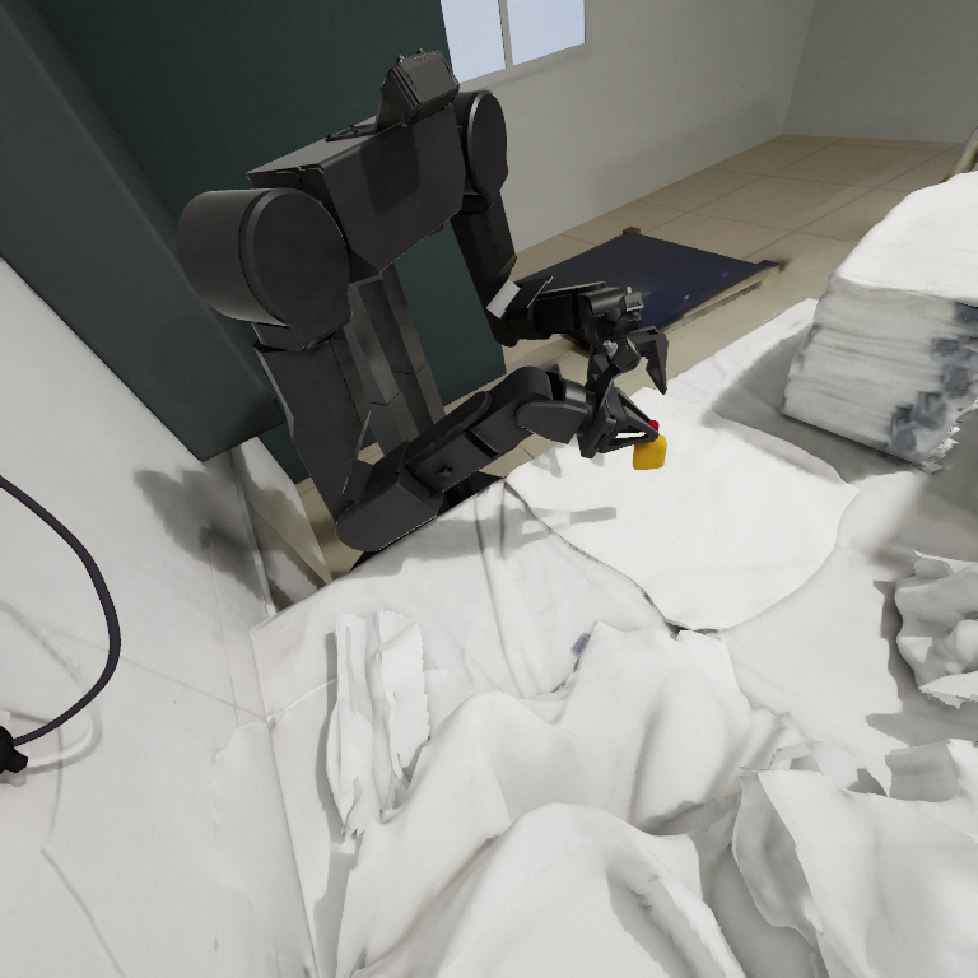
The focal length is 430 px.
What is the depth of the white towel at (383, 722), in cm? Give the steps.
Physical size ≈ 11.8 cm
Edges: (330, 722), (427, 722)
Size in the image = 427 − 330 = 97 px
Distance from the camera = focal length × physical size ÷ size in the image = 430 × 11.8 ÷ 97 = 52.3 cm
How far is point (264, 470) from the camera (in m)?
1.515
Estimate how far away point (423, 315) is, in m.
1.808
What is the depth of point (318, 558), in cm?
155.7
